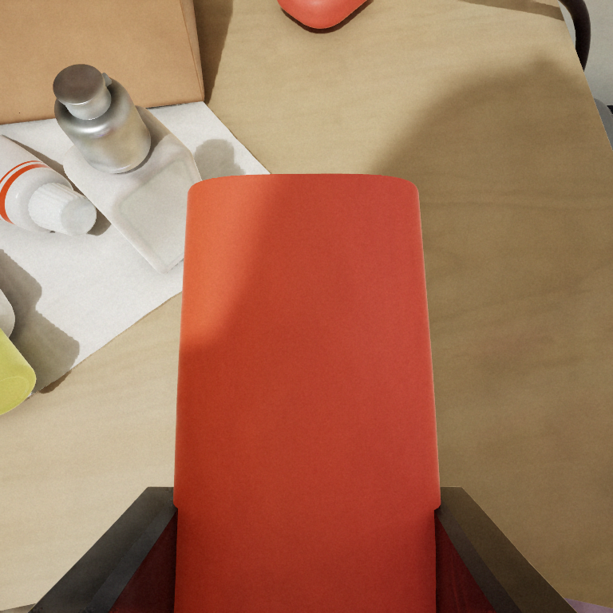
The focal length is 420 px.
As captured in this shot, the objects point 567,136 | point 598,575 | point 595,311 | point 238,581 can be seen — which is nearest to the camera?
point 238,581

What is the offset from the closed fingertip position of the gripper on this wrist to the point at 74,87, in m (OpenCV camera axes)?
(-0.052, -0.089, 0.025)

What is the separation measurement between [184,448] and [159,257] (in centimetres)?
10.8

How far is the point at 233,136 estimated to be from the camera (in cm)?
18.2

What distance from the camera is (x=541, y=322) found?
16.9cm

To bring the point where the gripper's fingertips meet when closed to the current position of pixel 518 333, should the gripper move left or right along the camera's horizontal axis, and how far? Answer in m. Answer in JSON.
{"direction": "right", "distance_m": 0.084}

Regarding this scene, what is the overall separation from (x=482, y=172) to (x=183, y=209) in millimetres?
130

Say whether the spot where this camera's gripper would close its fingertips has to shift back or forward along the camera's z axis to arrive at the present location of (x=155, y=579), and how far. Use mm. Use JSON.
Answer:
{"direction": "back", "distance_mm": 20}

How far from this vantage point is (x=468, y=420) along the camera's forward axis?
158 millimetres

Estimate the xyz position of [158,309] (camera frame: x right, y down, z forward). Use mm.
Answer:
(-58, 1, 165)

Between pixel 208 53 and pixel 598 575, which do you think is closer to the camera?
pixel 598 575

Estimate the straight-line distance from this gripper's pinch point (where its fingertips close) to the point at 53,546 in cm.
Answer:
12.0

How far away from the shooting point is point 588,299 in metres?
0.172

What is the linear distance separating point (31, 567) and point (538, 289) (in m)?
0.212

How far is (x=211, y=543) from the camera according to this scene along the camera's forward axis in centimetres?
5.6

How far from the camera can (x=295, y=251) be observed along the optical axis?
64 millimetres

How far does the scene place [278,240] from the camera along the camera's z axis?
0.212 ft

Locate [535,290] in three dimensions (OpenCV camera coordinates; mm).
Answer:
(94, -6, 172)

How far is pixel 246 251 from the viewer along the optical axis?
0.211ft

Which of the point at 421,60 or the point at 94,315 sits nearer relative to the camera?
the point at 94,315

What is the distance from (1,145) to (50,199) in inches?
1.78

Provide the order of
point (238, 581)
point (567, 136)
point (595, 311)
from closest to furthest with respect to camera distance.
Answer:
1. point (238, 581)
2. point (595, 311)
3. point (567, 136)

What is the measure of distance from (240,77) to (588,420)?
0.207 meters

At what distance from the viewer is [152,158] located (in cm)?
11.6

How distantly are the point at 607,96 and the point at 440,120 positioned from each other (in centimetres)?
109.4

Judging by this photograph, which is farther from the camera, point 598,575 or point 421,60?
point 421,60

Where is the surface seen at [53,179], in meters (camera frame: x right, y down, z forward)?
(-0.094, -0.047, 0.157)
